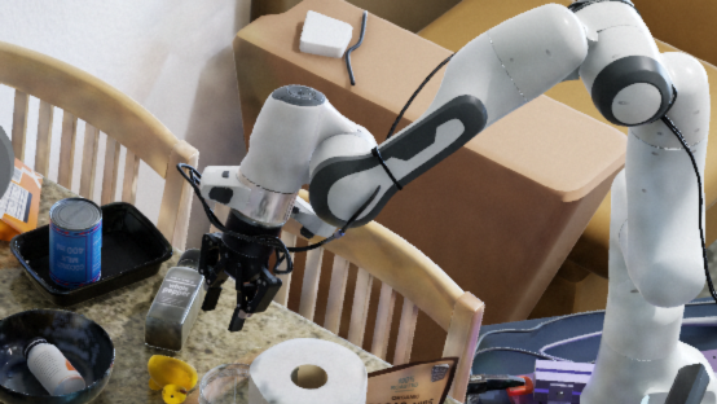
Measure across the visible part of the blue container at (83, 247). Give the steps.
True span ~ 7.3 cm
Opposite edges: (49, 243), (100, 243)
Span in the image = 100 - 49 = 51 px
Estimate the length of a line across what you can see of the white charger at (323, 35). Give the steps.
True span ~ 8.5 cm
Opposite edges: (302, 30), (349, 42)
Span in the image = sqrt((349 - 302)**2 + (42 - 30)**2) = 49 px
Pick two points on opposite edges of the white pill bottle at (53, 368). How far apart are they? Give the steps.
True span ~ 4.9 cm
Opposite edges: (39, 381), (66, 358)
Span in the image = sqrt((66 - 39)**2 + (381 - 358)**2) = 35 px
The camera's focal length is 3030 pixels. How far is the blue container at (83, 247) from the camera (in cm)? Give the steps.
Distance = focal length * true span / span in the image = 3030 * 7.3 / 51 = 433.7 cm
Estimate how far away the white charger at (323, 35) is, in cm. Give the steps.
Distance = focal length * true span / span in the image = 3030 * 8.5 / 49 = 525.6 cm
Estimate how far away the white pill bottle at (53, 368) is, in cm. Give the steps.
Distance = focal length * true span / span in the image = 3030 * 4.9 / 35 = 424.2 cm
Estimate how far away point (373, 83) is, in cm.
527.9
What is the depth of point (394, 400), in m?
4.025
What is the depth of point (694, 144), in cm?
413.6
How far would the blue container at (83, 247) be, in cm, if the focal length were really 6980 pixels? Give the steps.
Distance = focal length * true span / span in the image = 6980 * 7.3 / 51 = 999.1 cm
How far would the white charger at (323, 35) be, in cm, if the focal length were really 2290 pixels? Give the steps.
Distance = focal length * true span / span in the image = 2290 * 8.5 / 49 = 397.2 cm
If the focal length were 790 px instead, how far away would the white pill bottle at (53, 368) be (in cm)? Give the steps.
Distance = focal length * true span / span in the image = 790 * 4.9 / 35 = 110.6 cm
